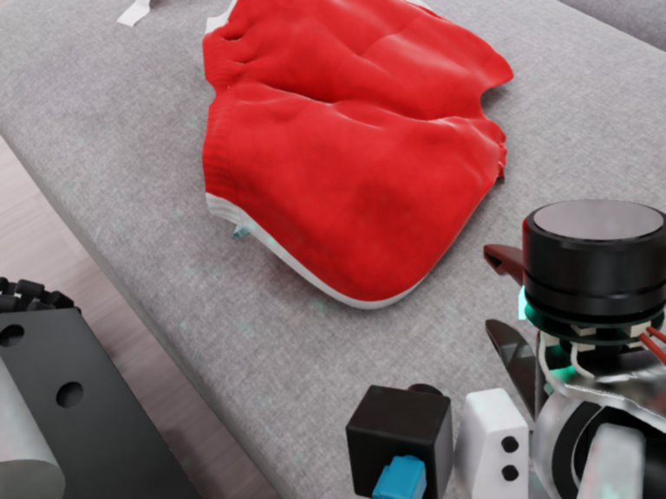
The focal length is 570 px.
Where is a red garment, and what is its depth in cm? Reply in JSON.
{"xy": [388, 111], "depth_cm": 38.0}
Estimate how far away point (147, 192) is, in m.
0.47
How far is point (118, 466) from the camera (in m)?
0.54
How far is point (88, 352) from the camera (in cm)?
60.4
